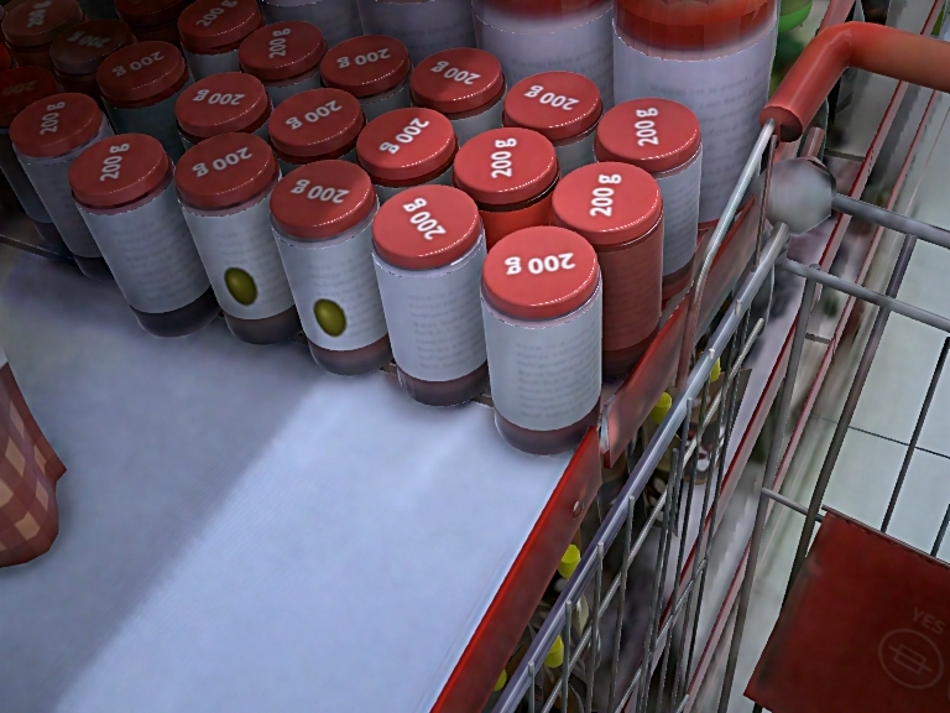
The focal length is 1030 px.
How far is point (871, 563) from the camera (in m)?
0.593
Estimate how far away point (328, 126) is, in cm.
55.2
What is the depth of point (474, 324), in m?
0.515
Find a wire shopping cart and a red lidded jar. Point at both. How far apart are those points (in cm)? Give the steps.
Wire shopping cart: pixel (846, 605), depth ≈ 61.1 cm
Red lidded jar: pixel (549, 367), depth ≈ 47.0 cm
Gap across the image ≈ 23.5 cm
Depth gap = 61.1 − 47.0 = 14.1 cm
Distance = √(gap across the image² + depth gap²) = √(23.5² + 14.1²) = 27.4 cm
